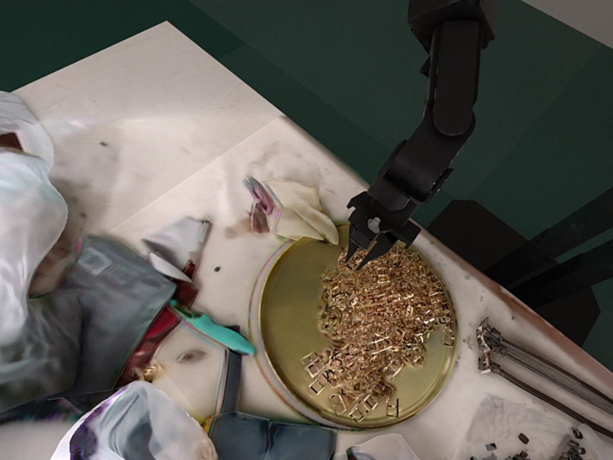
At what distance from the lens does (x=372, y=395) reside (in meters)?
0.539

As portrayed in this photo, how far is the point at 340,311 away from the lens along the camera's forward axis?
587 mm

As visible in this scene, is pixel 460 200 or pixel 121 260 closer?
pixel 121 260

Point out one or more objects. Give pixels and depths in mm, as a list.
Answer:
- grey fabric (97, 277): 582 mm
- round gold tray (280, 298): 601 mm
- cream cloth (305, 217): 658 mm
- dark red strip (170, 322): 567 mm
- dark grey strip (236, 365): 545 mm

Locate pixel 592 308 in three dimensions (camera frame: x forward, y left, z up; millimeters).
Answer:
(1173, -966, -266)

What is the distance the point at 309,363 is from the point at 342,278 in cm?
15.5

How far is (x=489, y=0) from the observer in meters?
0.440

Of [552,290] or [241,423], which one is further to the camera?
[552,290]

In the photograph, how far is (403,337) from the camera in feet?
1.892

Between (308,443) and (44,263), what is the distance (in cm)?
51.6

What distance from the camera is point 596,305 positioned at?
46.41 inches

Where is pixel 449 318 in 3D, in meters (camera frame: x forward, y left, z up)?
(0.599, -0.247, -0.153)

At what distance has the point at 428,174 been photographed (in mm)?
424

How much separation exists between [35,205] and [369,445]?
60.2cm

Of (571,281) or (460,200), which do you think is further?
(460,200)

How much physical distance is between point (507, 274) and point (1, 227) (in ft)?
3.628

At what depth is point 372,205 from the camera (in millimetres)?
481

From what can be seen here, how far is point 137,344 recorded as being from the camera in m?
0.543
